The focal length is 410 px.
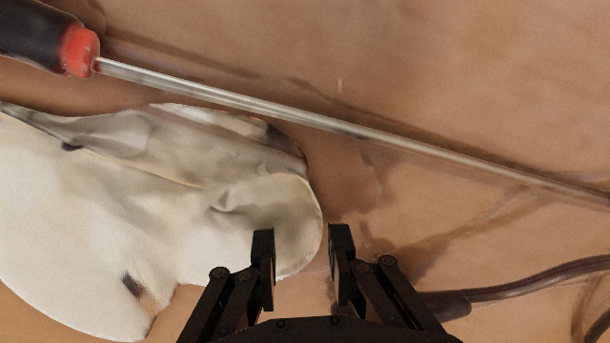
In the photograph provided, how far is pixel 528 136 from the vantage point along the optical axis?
17.8 centimetres

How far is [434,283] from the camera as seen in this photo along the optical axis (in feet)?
0.725

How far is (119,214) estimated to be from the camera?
0.577ft

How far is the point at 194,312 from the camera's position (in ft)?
0.439

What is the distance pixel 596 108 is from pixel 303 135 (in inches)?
4.93

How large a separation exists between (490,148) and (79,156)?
0.565 ft

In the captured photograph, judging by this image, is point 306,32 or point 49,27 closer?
point 49,27

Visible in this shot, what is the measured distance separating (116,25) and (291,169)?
8.5 centimetres

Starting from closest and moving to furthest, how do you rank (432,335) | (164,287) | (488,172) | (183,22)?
(432,335) < (183,22) < (488,172) < (164,287)

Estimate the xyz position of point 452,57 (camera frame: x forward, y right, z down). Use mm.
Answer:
(158, 57, -44)

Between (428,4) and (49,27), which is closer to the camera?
(49,27)

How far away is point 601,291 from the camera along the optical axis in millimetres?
233

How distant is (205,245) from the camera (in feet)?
0.624

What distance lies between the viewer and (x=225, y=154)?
168 mm

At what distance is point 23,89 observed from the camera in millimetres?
153

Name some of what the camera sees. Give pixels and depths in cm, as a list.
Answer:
- long screwdriver [36,47]: 12.2 cm
- dark brown power cord [446,299]: 18.2 cm

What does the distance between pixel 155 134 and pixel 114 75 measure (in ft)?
0.101

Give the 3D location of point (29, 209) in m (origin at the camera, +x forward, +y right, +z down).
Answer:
(0.171, -0.117, 0.016)
